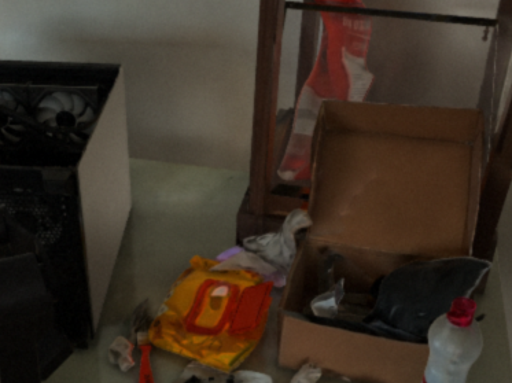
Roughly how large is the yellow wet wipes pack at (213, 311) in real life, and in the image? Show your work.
Physical size ≈ 16.0 cm
Edges: (167, 294), (263, 330)
Apparent size = √((263 - 167)² + (330 - 294)²) = 103 px
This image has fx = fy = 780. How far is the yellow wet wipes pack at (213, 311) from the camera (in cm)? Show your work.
Distance from the camera = focal length × physical size / apparent size = 780 × 16.0 / 103 = 121.2 cm
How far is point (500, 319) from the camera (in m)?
1.23
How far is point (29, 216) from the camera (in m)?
1.05
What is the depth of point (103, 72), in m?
1.34
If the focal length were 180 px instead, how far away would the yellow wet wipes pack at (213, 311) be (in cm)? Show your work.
Distance from the camera = focal length × physical size / apparent size = 180 × 16.0 / 103 = 28.0 cm
